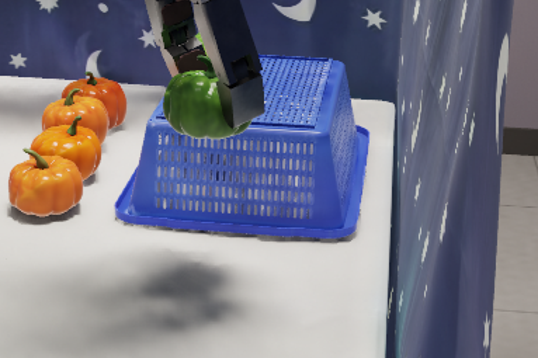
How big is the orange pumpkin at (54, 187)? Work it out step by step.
Actual span ≈ 8.0 cm
Edge pixels: (10, 176), (82, 195)
Apparent span = sqrt((82 - 10)^2 + (195 - 176)^2) = 74 px
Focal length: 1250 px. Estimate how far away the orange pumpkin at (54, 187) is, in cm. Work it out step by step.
Depth = focal length * actual span / apparent span = 1250 * 8.0 / 74 = 135.1 cm
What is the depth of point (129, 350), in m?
1.091
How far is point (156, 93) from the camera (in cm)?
174.5
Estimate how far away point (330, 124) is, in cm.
133.3
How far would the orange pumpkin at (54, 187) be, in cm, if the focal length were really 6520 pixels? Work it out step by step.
Depth = focal length * actual span / apparent span = 6520 * 8.0 / 74 = 704.9 cm
